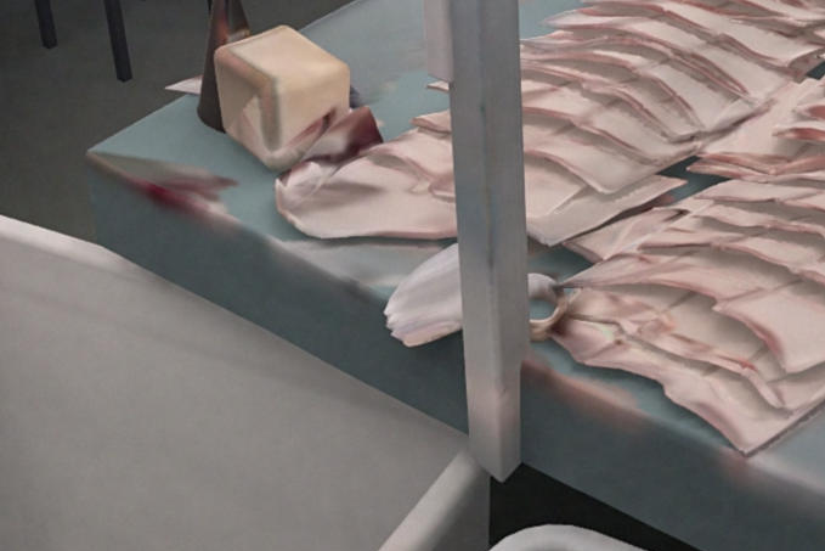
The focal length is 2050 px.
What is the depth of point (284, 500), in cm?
245.8
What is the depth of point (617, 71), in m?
2.276
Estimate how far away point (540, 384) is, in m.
1.938
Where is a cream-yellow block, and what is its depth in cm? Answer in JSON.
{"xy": [271, 66], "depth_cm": 218.8}
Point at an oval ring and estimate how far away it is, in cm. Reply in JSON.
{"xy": [543, 291], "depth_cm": 200.9}
